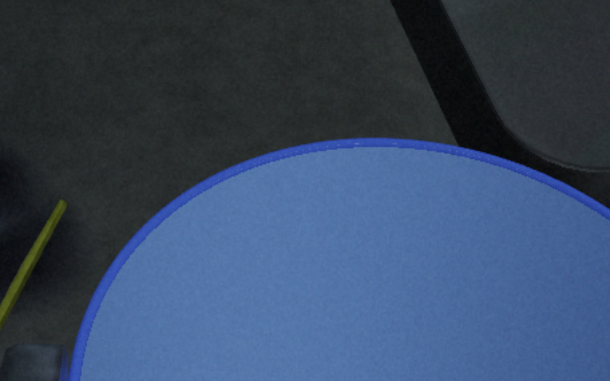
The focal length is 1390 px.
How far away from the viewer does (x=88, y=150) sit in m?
1.309

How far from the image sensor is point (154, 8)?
1445 millimetres

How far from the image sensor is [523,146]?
26.1cm

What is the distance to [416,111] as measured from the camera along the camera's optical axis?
1.390 metres

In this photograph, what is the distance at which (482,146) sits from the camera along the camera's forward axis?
274 mm

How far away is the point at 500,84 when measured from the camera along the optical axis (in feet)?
0.887

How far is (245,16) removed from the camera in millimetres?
1451

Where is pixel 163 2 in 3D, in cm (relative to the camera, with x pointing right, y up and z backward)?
(-14.8, 19.8, -145.3)

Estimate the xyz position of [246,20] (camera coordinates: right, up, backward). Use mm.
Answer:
(-61, 177, -1448)

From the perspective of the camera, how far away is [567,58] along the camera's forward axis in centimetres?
27.7

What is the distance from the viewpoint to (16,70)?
1.366 meters

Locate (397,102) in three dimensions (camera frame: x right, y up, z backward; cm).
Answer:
(9.2, 8.8, -139.5)
